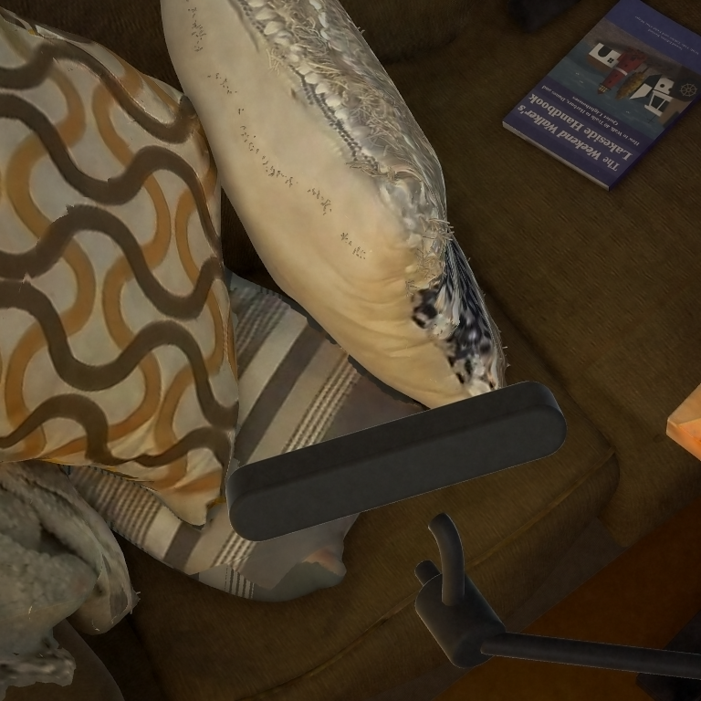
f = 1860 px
- The spot at [145, 151]: less than 1 metre from camera? Write 1 for yes and 0 for no.
- 0
- distance camera the cream tasselled pillow at [311, 88]
Round it. Answer in a sentence.
- It's roughly 1.6 metres from the lens.
- Compare the depth of the spot at [173, 694] and the purple book at [600, 75]. Which is farther? Answer in a sentence.
- The purple book at [600, 75] is more distant.
- distance from camera to the spot at [558, 165]? Round it. Tell me briefly.
- About 2.1 metres.
- Work out how far the spot at [169, 501] is from the camera's viewpoint. Round it. Tell me briefly.
- 1.8 metres from the camera.
- How far into the scene is the spot at [325, 166], counting from the camera? Round it. Answer in a sentence.
- It's 1.6 metres away.
